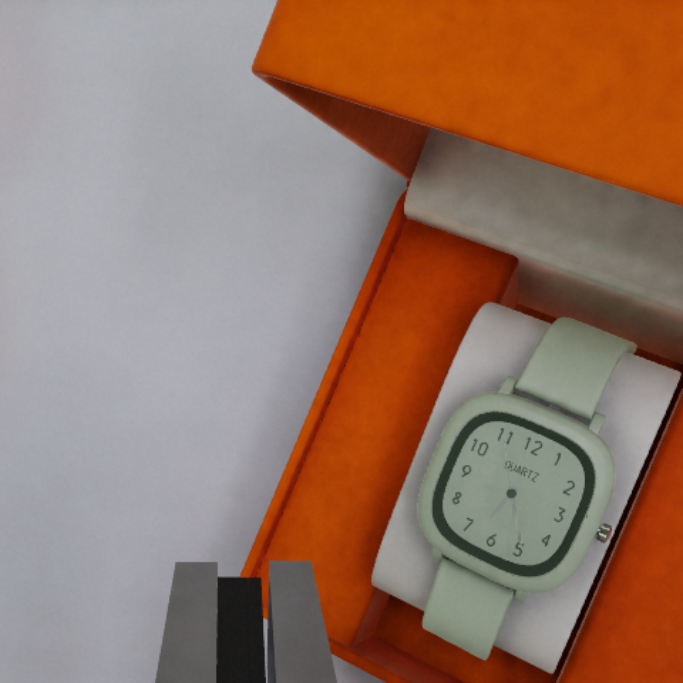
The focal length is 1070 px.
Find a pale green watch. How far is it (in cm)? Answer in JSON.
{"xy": [542, 487], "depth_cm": 21.0}
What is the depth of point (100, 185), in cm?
32.1
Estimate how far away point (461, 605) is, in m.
0.22
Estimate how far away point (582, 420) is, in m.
0.22
